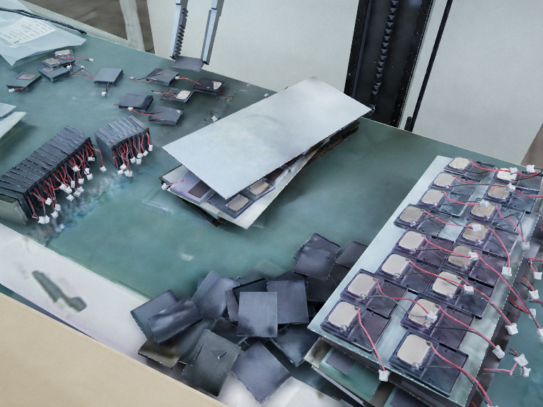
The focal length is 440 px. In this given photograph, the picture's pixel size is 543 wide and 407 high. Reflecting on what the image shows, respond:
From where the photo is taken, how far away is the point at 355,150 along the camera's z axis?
17.27 inches

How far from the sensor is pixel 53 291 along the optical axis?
1.016ft

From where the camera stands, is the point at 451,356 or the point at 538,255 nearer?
the point at 451,356

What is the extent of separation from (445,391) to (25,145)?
41.6cm

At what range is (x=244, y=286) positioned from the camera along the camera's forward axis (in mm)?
304

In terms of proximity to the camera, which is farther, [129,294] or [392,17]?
[392,17]

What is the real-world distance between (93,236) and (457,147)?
1.164ft

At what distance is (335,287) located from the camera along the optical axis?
30.6 cm

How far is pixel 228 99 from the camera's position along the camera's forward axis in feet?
1.634

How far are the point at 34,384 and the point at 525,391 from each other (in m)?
0.293

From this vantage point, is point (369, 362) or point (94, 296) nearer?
point (369, 362)

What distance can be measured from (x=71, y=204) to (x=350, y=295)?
251 millimetres

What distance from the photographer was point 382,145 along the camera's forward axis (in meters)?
0.446

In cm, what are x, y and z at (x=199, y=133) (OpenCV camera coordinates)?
(-6.3, -6.1, 38.7)

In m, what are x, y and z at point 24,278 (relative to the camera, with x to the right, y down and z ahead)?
(-0.178, 0.054, 0.316)

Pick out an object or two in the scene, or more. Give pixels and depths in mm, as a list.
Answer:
- thin dark plate (165, 326): 282 mm
- black rectangular module (454, 299): 238 mm
- grey plate (270, 128): 407 mm

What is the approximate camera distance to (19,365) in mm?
259

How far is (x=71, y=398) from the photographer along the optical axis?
24.7cm
